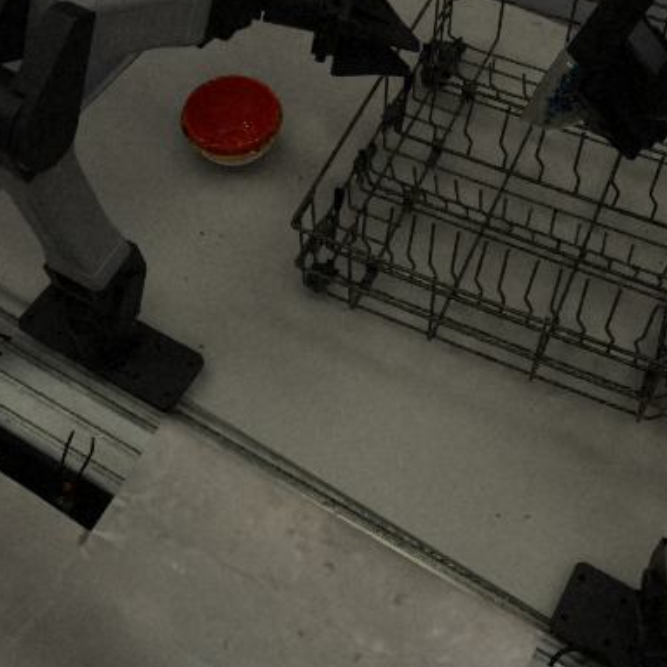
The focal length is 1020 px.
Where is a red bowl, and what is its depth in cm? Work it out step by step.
Pixel: (213, 115)
Edge pixels: (183, 115), (278, 115)
Size in the image = 278 − 183 = 95 px
True size ≈ 11.1 cm
Depth = focal length × true size / size in the image = 1020 × 11.1 / 95 = 119.2 cm
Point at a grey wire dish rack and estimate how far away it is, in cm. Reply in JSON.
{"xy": [324, 270], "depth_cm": 109.1}
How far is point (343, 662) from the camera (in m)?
0.893
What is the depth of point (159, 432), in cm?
102.1
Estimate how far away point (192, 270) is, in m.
1.142
